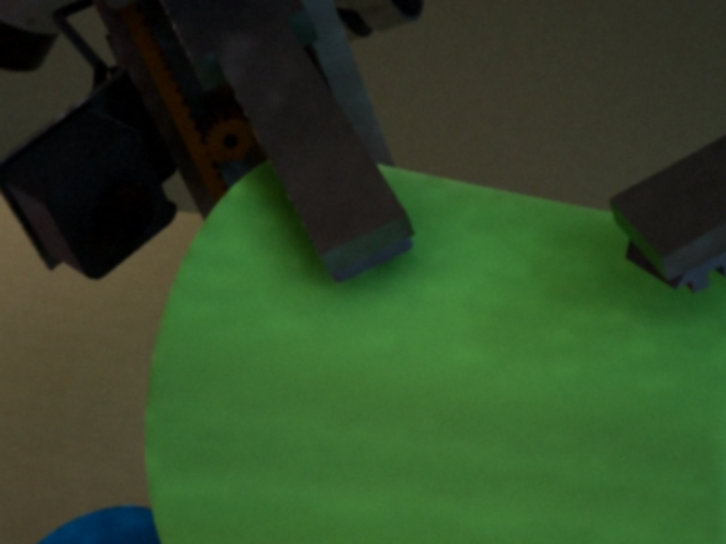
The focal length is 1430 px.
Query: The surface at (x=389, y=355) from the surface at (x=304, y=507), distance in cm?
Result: 2.3 cm
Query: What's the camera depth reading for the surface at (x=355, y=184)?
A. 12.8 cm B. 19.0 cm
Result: B.
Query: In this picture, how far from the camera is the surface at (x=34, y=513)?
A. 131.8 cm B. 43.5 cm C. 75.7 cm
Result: C.
